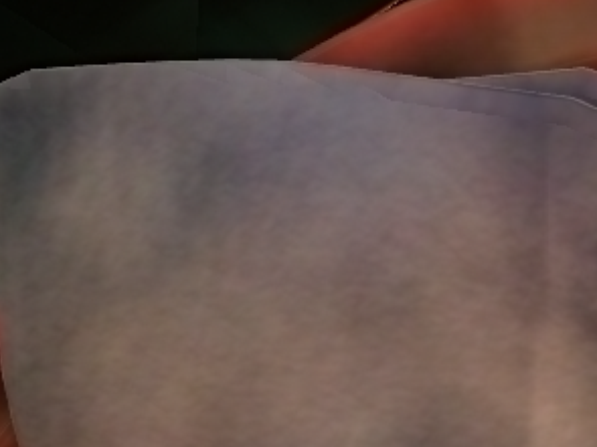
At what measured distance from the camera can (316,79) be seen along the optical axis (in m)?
0.075

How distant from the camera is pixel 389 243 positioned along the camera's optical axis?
7.4 cm

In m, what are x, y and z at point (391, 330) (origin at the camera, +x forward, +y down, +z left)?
(0.075, 0.007, -0.006)

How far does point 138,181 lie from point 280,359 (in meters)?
0.015

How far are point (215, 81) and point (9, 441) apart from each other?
0.111 ft

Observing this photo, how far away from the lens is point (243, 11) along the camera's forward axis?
0.137m

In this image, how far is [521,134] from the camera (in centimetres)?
7.0

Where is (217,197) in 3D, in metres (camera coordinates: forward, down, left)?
(0.077, -0.002, 0.005)

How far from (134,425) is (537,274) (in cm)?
3.0

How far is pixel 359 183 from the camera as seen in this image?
0.074 meters

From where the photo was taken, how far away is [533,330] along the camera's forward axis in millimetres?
73

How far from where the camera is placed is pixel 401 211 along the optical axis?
7.3 cm

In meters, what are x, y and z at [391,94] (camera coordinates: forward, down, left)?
(0.073, -0.008, -0.006)

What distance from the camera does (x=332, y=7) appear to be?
0.144 meters

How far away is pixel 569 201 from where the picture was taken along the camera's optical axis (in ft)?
0.228
